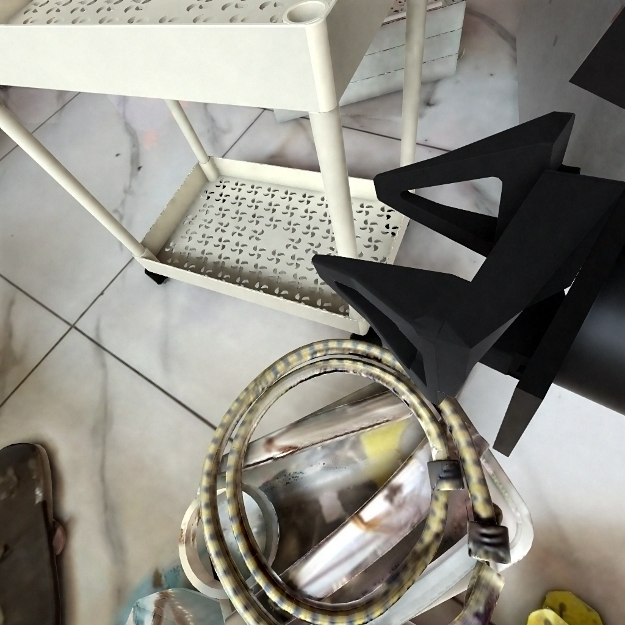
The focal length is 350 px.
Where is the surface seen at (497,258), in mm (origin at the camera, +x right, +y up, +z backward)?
(53, 15, -102)

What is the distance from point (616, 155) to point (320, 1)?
239mm

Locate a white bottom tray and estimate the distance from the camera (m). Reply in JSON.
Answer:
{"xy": [206, 174], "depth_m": 0.538}

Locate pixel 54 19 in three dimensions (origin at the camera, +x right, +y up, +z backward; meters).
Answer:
(-0.199, 0.226, -0.273)

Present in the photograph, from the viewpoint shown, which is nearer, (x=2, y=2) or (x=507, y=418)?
(x=507, y=418)

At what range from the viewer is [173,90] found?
0.186 metres

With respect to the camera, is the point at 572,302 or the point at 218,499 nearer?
the point at 572,302

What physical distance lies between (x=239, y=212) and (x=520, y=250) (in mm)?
456

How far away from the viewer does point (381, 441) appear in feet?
0.748

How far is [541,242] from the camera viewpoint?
102 millimetres

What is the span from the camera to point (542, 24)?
1.352 feet

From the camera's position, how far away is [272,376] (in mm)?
213

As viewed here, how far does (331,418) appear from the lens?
21.0 cm

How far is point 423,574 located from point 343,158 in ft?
0.724

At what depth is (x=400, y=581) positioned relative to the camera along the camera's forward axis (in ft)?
0.559

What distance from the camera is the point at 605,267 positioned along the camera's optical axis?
9.0 cm

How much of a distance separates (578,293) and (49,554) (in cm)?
51.0

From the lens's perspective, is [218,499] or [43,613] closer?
[218,499]
